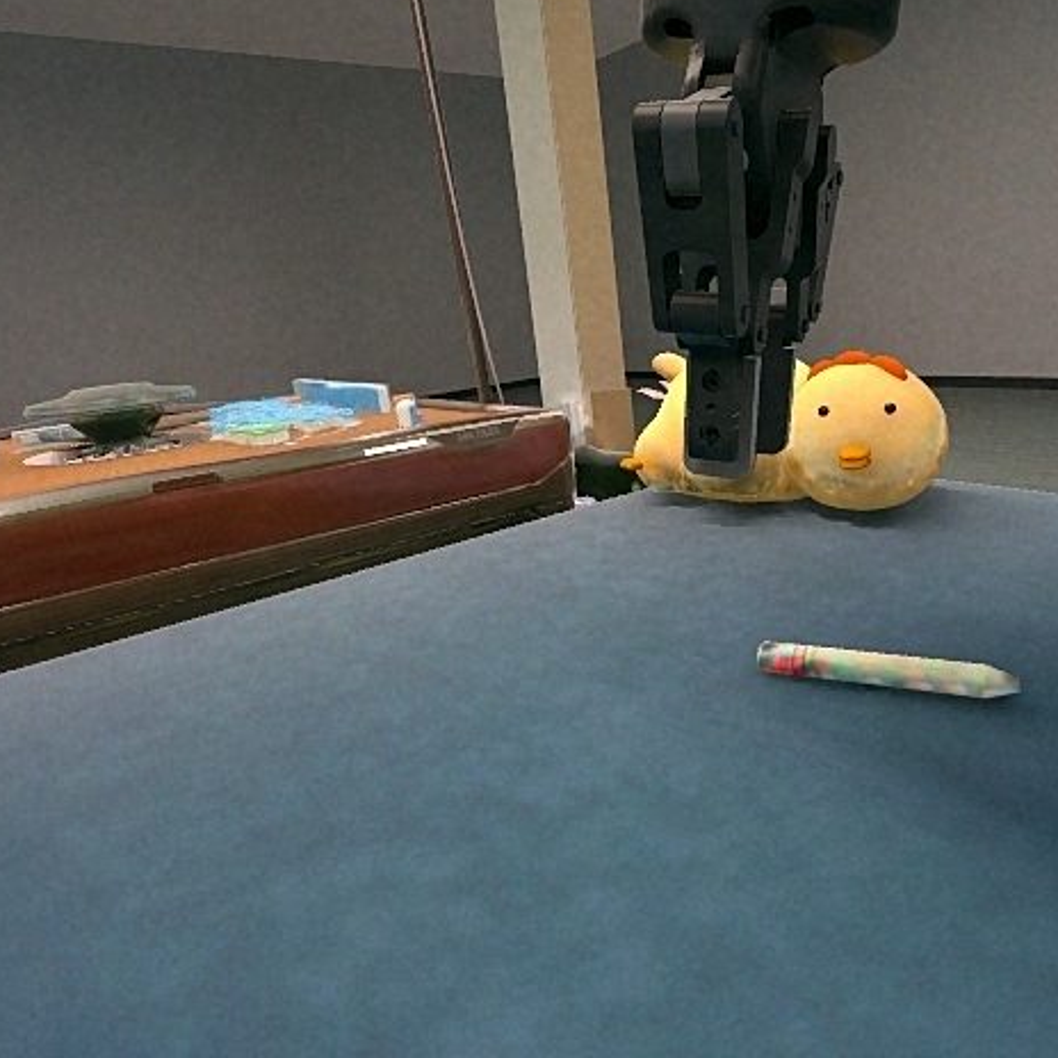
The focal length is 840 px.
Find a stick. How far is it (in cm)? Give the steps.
Pixel: (815, 660)
Edges: (757, 657), (1021, 685)
Span in the image = √((1021 − 757)² + (685 − 657)²) = 265 px
Physical span ≈ 9.2 cm
Distance = focal length × physical span ÷ span in the image = 840 × 9.2 ÷ 265 = 29.2 cm
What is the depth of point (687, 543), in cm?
50.3
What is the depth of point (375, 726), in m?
0.317
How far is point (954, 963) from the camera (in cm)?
18.5
